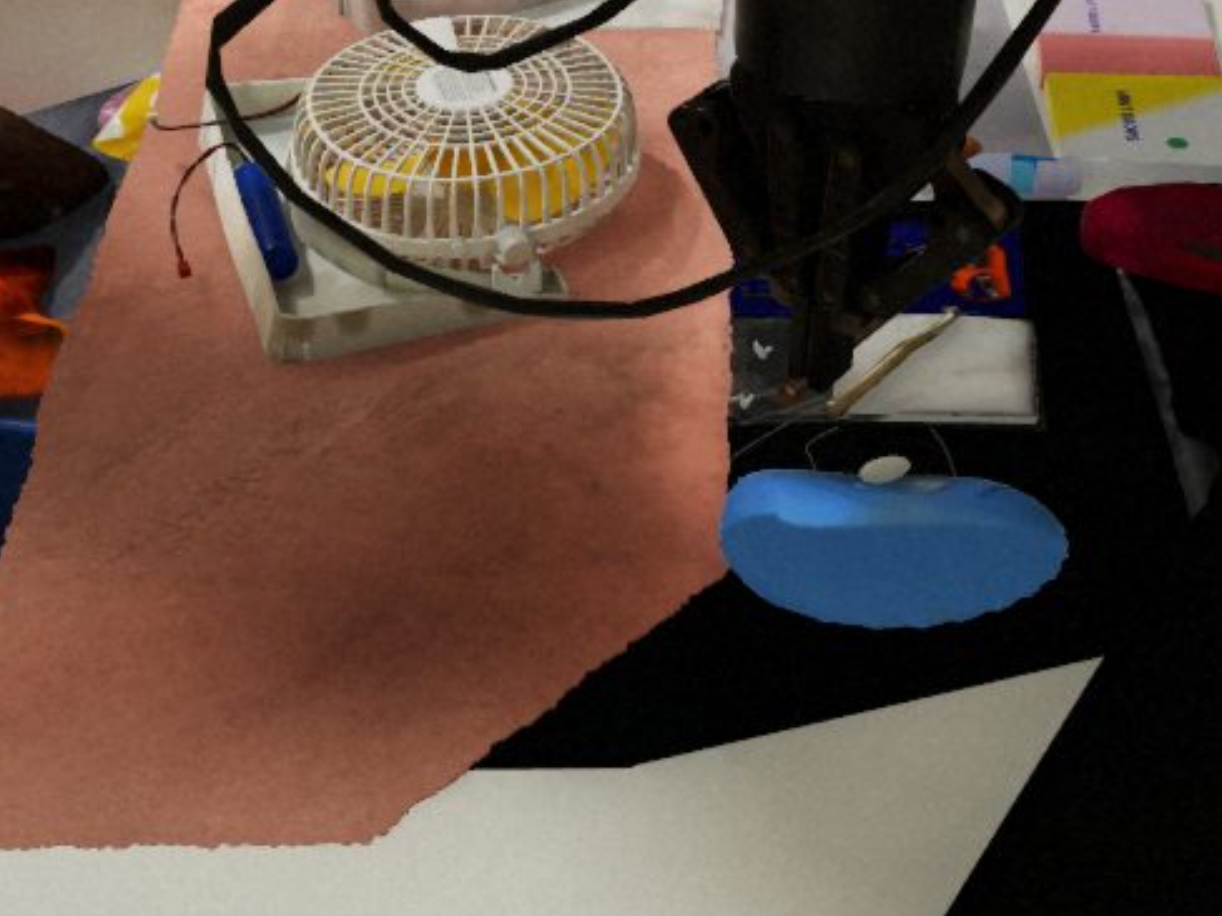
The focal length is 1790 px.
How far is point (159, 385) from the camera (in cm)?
75.8
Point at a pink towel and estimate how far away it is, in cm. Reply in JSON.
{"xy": [209, 691], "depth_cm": 64.3}
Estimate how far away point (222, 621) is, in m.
0.666
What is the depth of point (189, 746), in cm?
62.6
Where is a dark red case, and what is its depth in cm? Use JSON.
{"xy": [1193, 237], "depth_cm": 80.1}
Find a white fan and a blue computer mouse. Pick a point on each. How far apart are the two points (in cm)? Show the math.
White fan: at (475, 136), depth ~ 78.5 cm
Blue computer mouse: at (809, 550), depth ~ 66.3 cm
Difference across the image ~ 23.4 cm
Depth difference = 78.5 - 66.3 = 12.2 cm
Total distance = sqrt(difference across the image**2 + depth difference**2) = sqrt(23.4**2 + 12.2**2) = 26.4 cm
